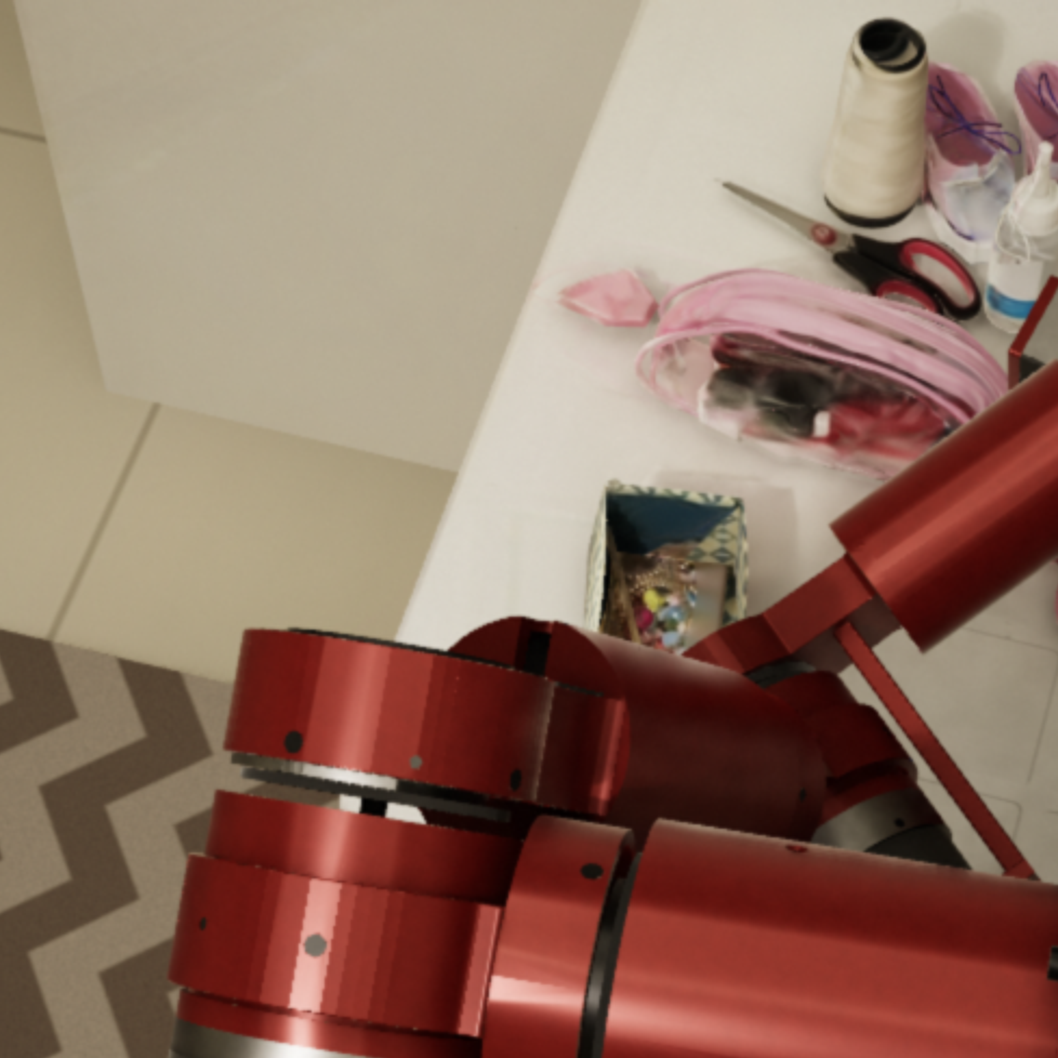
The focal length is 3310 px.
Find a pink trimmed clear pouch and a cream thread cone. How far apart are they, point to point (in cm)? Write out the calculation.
Pink trimmed clear pouch: at (821, 405), depth: about 162.1 cm
Cream thread cone: at (896, 61), depth: about 166.8 cm
Difference in the image plane: about 18.1 cm
Depth difference = 166.8 - 162.1 = 4.7 cm
Total distance = sqrt(difference in the image plane^2 + depth difference^2) = sqrt(18.1^2 + 4.7^2) = 18.7 cm
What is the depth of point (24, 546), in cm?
251.4
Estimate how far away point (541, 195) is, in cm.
223.9
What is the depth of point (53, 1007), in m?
2.29
